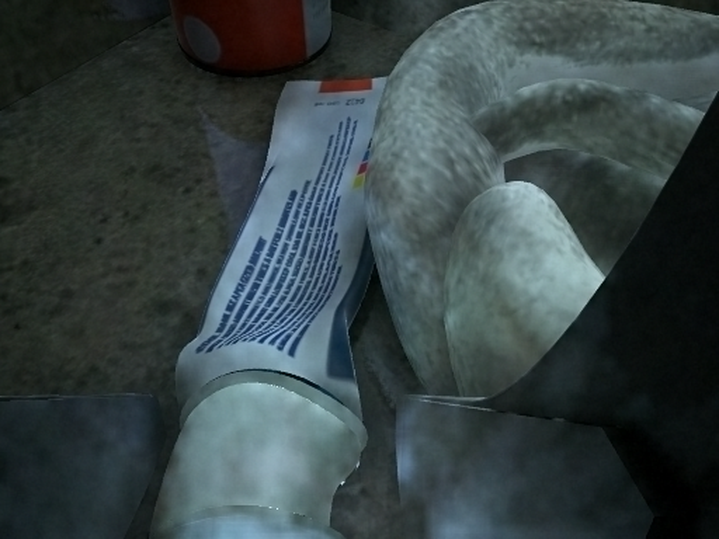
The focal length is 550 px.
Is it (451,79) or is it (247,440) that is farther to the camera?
(451,79)

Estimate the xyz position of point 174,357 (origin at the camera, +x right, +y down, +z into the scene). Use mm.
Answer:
(-44, 21, 132)

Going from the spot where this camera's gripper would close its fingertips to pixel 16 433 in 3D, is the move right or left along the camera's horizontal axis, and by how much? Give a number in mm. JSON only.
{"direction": "left", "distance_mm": 25}

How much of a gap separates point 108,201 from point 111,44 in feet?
0.272

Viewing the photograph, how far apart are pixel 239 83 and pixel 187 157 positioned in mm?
42

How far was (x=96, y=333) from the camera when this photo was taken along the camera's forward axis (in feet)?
0.448

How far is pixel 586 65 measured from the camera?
134 millimetres

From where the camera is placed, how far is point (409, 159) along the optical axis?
0.108 meters

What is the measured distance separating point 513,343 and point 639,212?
43 millimetres

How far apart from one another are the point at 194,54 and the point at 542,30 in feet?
0.418

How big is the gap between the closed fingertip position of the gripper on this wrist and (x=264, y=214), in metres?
0.051

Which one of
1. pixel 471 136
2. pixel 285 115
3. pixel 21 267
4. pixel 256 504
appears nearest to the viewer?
pixel 256 504

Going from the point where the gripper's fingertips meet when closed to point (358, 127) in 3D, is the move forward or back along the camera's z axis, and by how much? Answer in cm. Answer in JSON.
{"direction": "forward", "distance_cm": 5.9}

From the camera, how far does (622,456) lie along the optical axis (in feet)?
0.074

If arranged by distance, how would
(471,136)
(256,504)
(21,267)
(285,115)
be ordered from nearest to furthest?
(256,504), (471,136), (21,267), (285,115)

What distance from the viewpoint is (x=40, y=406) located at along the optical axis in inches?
2.80

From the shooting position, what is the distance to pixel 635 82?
134 mm

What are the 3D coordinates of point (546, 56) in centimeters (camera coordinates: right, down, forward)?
(4.5, -5.2, 13.3)

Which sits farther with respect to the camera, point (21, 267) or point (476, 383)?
point (21, 267)

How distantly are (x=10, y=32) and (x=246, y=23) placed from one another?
76 mm

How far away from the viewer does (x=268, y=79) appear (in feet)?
0.664

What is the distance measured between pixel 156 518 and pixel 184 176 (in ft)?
0.373

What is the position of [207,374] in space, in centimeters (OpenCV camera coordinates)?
(-2.8, 1.9, 10.1)

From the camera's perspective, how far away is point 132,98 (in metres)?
0.195

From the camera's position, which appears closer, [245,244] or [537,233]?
[537,233]

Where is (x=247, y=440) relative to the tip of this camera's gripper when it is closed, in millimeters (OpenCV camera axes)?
(-1, -3, -25)

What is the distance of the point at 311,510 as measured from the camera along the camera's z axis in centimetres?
8.4
